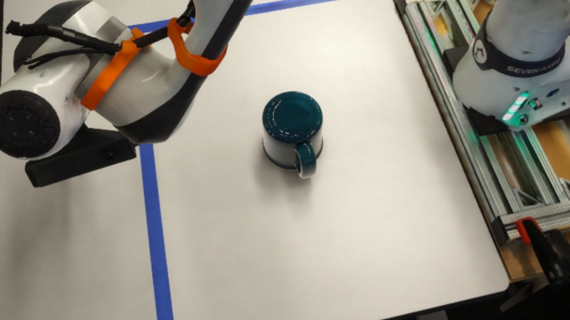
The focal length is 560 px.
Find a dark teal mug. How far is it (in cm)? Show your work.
Position in the image: (299, 110)
Edge pixels: (292, 91), (292, 170)
Apparent span = 170 - 91 = 79 px
Physical span ≈ 13.2 cm
Depth = focal length × physical span / apparent span = 560 × 13.2 / 79 = 93.6 cm
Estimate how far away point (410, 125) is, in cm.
96.0
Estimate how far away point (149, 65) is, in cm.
59.1
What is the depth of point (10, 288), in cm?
84.1
